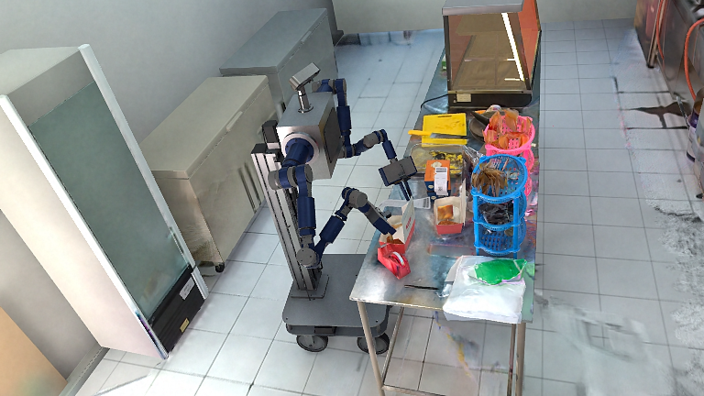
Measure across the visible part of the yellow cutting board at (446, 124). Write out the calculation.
True span ≈ 24.1 cm
Opposite edges: (423, 124), (465, 124)
Apparent span = 465 - 423 = 42 px
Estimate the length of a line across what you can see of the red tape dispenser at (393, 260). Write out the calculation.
True span ≈ 16.8 cm
Opposite edges: (379, 246), (407, 274)
Apparent span = sqrt((407 - 379)^2 + (274 - 246)^2) = 40 px
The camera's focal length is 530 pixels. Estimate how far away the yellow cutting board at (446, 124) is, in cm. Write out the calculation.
Distance from the camera = focal length * true span / apparent span = 530 * 24.1 / 42 = 304.1 cm
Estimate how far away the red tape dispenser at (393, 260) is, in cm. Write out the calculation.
Distance from the camera = focal length * true span / apparent span = 530 * 16.8 / 40 = 222.6 cm
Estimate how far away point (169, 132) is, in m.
3.42
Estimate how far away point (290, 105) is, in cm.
225.1
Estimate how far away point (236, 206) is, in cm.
355.7
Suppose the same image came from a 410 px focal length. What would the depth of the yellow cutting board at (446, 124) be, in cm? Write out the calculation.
Distance from the camera = focal length * true span / apparent span = 410 * 24.1 / 42 = 235.3 cm
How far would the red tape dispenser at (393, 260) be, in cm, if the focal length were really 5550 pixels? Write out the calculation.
Distance from the camera = focal length * true span / apparent span = 5550 * 16.8 / 40 = 2331.0 cm
